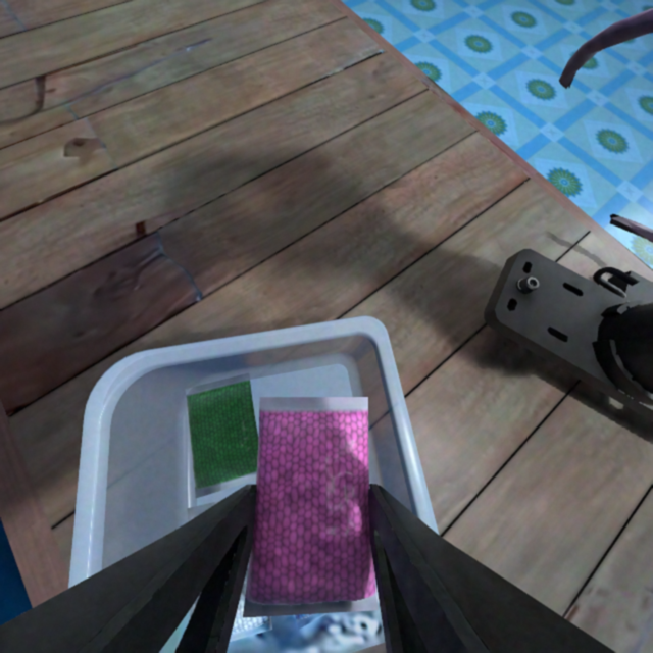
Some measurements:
Measured along the approach axis, the fingertips are short of the green bead packet near (235,438) by 6 cm.
For alignment with the green bead packet near (235,438), the direction of travel is left.
